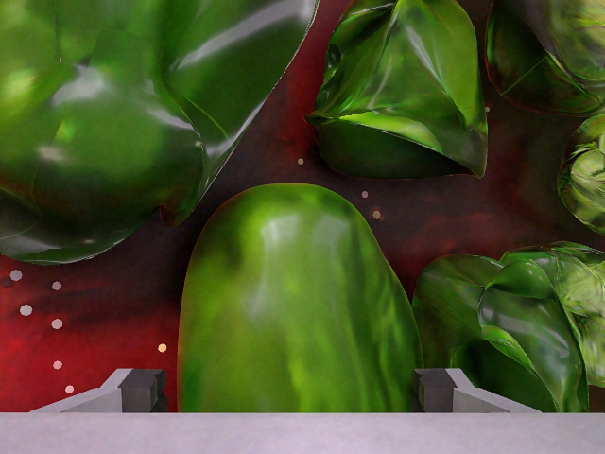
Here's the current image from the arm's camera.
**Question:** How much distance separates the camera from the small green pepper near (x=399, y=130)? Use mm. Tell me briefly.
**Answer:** 174 mm or so.

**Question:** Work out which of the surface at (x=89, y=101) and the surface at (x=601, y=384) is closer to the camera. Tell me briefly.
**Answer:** the surface at (x=89, y=101)

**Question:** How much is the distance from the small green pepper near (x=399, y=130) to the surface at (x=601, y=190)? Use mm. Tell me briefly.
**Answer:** Around 141 mm, point to point.

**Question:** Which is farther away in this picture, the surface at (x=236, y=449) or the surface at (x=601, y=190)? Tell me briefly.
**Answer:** The surface at (x=601, y=190), by depth.

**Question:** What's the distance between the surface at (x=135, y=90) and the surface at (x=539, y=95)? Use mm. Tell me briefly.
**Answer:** Around 170 mm.

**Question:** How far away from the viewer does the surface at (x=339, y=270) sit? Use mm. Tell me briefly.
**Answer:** Looks like 156 mm.

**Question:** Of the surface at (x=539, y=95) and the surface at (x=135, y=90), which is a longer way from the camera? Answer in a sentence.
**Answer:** My answer is the surface at (x=539, y=95).

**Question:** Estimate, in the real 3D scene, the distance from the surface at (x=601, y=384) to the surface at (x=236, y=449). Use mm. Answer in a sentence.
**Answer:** That's roughly 202 mm.

